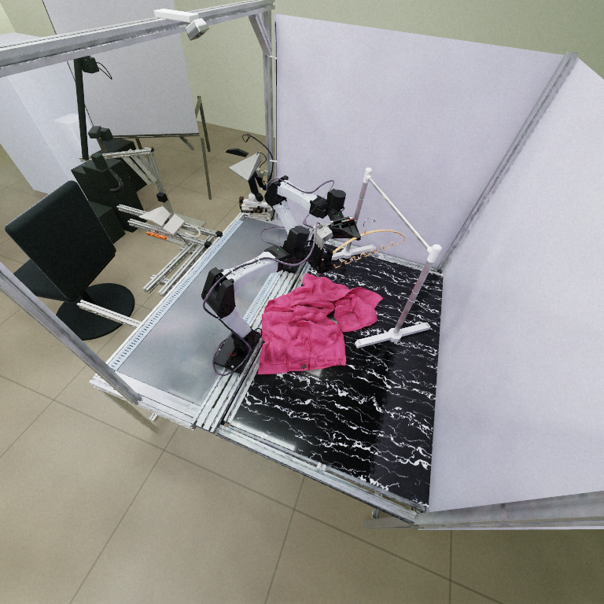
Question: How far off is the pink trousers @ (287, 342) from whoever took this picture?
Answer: 1.23 m.

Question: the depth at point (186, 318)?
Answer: 1.30 m.

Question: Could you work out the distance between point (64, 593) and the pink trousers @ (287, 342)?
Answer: 1.49 m.

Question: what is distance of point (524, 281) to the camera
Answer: 0.80 m.

